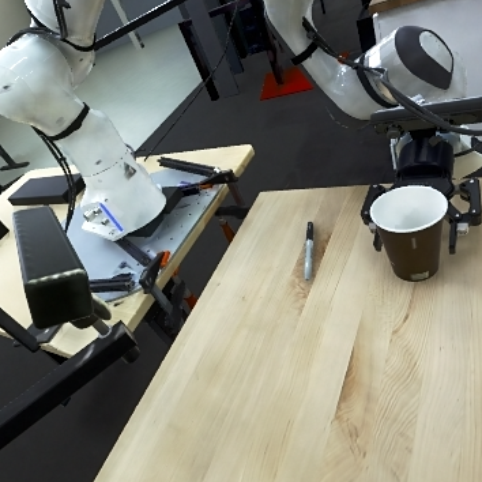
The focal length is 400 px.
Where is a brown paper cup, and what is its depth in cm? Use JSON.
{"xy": [418, 247], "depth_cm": 49.2}
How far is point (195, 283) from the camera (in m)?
2.125
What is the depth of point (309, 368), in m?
0.514
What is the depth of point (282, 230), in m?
0.738
